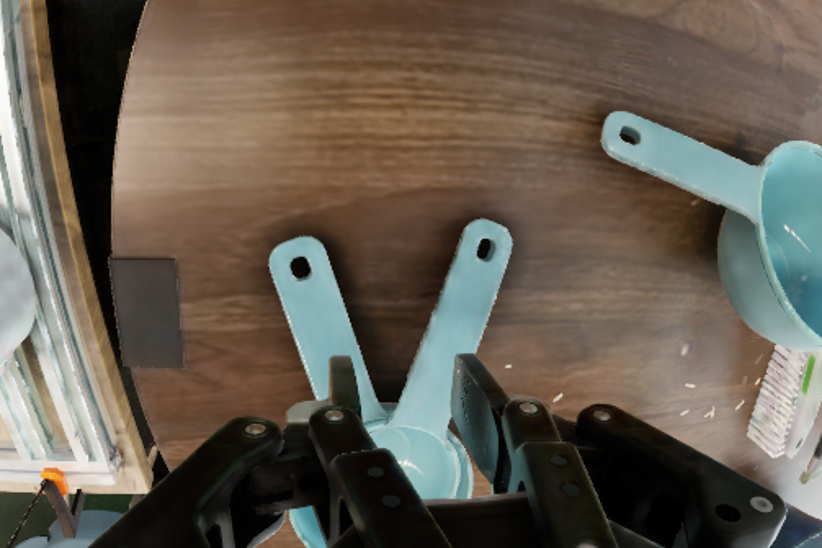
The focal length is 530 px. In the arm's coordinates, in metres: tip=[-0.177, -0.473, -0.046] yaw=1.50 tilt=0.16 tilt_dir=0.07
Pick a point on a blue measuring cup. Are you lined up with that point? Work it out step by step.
Blue measuring cup: pixel (314, 341)
Going straight down, the gripper lands at: (379, 307)
Error right in the image ≈ -0.027 m
Error up in the image ≈ -0.005 m
Image right, in the arm's axes = (cos(yaw), sin(yaw)) = (cos(1.50), sin(1.50)) = (0.071, 0.997)
Image up, in the arm's axes = (-sin(yaw), cos(yaw)) = (-0.997, 0.071)
Move = error right * image right + error up * image up = -0.027 * (0.071, 0.997) + (-0.005) * (-0.997, 0.071) = (0.003, -0.027) m
New position = tip + move = (-0.177, -0.473) + (0.003, -0.027) = (-0.174, -0.500) m
Length of the move = sqrt(0.003^2 + (-0.027)^2) = 0.027 m
Lined up (within 0.02 m)? 0.027 >= 0.02, so no
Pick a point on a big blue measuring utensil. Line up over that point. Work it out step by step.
Big blue measuring utensil: pixel (808, 308)
Going straight down, the gripper lands at: (379, 307)
Error right in the image ≈ 0.215 m
Error up in the image ≈ 0.016 m
Image right, in the arm's axes = (cos(yaw), sin(yaw)) = (cos(1.50), sin(1.50)) = (0.071, 0.997)
Image up, in the arm's axes = (-sin(yaw), cos(yaw)) = (-0.997, 0.071)
Move = error right * image right + error up * image up = 0.215 * (0.071, 0.997) + 0.016 * (-0.997, 0.071) = (-0.001, 0.215) m
New position = tip + move = (-0.177, -0.473) + (-0.001, 0.215) = (-0.178, -0.258) m
Length of the move = sqrt((-0.001)^2 + 0.215^2) = 0.215 m
Lined up before moving (within 0.02 m)? 0.215 >= 0.02, so no
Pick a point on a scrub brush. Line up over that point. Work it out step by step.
Scrub brush: pixel (791, 431)
Going straight down, the gripper lands at: (379, 307)
Error right in the image ≈ 0.272 m
Error up in the image ≈ -0.075 m
Image right, in the arm's axes = (cos(yaw), sin(yaw)) = (cos(1.50), sin(1.50)) = (0.071, 0.997)
Image up, in the arm's axes = (-sin(yaw), cos(yaw)) = (-0.997, 0.071)
Move = error right * image right + error up * image up = 0.272 * (0.071, 0.997) + (-0.075) * (-0.997, 0.071) = (0.094, 0.266) m
New position = tip + move = (-0.177, -0.473) + (0.094, 0.266) = (-0.083, -0.207) m
Length of the move = sqrt(0.094^2 + 0.266^2) = 0.282 m
Lined up before moving (within 0.02 m)? 0.282 >= 0.02, so no
